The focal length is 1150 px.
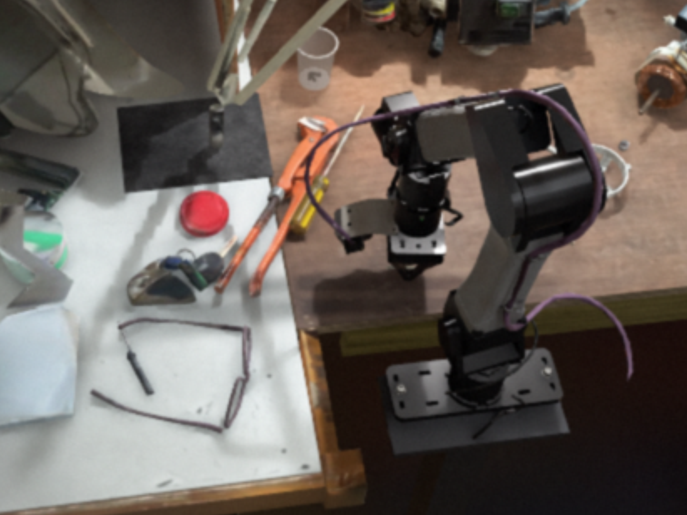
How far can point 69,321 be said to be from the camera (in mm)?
1395

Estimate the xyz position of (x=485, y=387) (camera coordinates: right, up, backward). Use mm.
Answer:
(159, -145, -1285)

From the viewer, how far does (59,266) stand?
142.7 centimetres

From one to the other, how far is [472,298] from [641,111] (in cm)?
55.1

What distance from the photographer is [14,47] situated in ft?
5.184

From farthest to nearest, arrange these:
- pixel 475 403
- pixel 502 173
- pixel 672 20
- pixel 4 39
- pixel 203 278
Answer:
pixel 672 20
pixel 4 39
pixel 203 278
pixel 475 403
pixel 502 173

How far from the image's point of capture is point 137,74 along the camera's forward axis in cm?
162.8

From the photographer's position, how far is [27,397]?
132.7 cm

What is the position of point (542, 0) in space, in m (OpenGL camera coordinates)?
(0.293, 0.379, -1.705)

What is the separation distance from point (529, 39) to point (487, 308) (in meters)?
0.612

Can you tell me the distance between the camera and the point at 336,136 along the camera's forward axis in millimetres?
1578

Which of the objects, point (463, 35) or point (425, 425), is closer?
point (425, 425)

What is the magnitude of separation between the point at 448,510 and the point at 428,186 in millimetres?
501

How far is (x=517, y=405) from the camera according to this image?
52.36 inches

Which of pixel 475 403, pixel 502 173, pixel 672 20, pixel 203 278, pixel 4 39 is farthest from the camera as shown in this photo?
pixel 672 20

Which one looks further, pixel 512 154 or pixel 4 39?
pixel 4 39

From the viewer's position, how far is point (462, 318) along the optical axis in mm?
1225

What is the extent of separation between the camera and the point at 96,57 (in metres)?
1.602

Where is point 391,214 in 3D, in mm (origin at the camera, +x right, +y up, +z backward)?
(58, 51, -1383)

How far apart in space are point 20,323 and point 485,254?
59.6cm

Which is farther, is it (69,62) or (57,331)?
(69,62)

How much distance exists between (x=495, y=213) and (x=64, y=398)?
1.918 ft

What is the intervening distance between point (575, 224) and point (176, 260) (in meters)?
0.580
